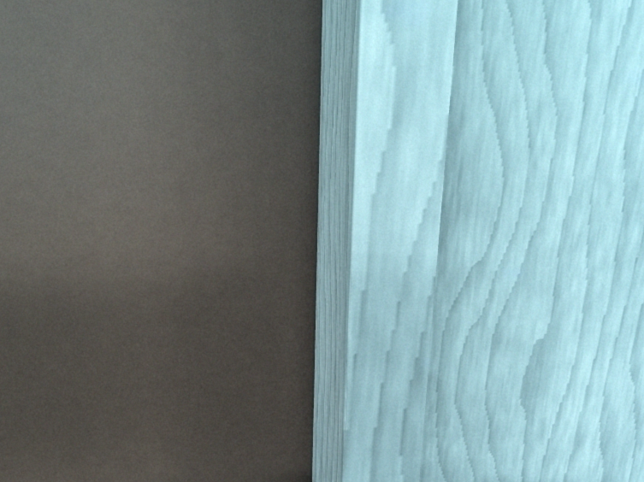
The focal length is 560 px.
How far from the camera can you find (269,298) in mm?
96

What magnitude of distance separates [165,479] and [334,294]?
0.202 feet

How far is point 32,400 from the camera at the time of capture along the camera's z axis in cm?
9.5

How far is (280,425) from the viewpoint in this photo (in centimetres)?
10.0

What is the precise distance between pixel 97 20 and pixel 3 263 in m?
0.04

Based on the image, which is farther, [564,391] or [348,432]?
[564,391]

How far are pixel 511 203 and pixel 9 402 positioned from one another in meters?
0.09

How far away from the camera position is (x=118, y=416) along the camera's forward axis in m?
0.10

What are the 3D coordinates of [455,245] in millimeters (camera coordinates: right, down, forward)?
(21, 1, 93)

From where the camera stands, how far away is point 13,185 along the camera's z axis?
0.295ft

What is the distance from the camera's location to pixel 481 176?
0.299ft

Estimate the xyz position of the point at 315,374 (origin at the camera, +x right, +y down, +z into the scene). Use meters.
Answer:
(-0.001, 0.024, 0.096)

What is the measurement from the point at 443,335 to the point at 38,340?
0.07 m

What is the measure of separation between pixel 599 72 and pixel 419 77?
5.3 cm

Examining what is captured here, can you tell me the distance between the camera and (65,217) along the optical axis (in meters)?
0.09

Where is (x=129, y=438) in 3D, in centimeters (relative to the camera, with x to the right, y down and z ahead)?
(-3.6, 3.7, 9.8)

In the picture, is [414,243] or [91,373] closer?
[414,243]

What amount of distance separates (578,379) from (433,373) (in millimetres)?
25

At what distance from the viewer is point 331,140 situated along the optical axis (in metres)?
0.07

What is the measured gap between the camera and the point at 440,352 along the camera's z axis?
3.75 inches

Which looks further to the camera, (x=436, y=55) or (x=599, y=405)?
(x=599, y=405)
